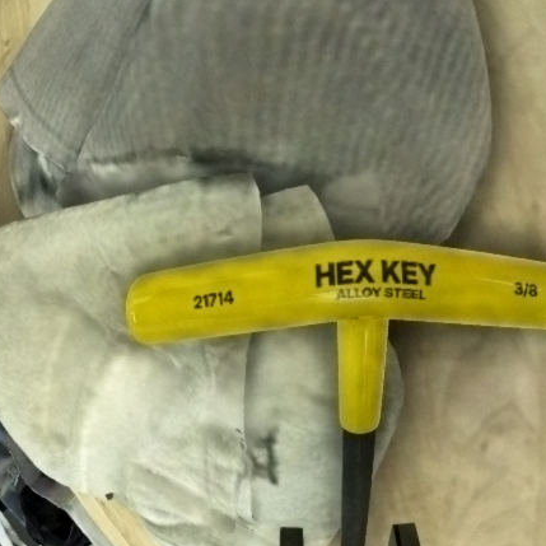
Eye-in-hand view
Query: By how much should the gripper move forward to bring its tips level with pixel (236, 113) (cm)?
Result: 0.8 cm
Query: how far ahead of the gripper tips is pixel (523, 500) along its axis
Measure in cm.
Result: 3.0 cm
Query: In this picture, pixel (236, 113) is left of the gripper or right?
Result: left
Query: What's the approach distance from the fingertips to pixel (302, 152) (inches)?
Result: 0.7 in
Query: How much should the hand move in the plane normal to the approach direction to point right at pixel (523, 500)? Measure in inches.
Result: right 3.3 in, down 1.0 in
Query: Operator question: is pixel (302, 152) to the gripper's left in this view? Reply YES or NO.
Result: YES
